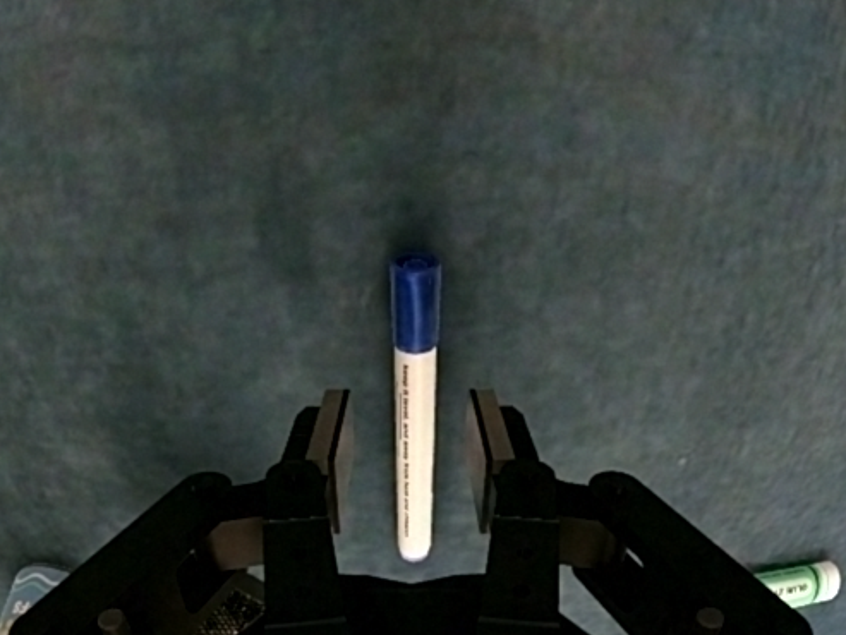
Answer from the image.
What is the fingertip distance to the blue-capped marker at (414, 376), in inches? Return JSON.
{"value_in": 1.9}

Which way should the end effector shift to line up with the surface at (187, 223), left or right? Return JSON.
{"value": "left"}

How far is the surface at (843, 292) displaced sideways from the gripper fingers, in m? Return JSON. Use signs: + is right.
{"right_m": 0.186}

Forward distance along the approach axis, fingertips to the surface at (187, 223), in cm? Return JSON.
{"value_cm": 5.5}

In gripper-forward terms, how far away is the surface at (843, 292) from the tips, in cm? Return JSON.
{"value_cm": 6.2}

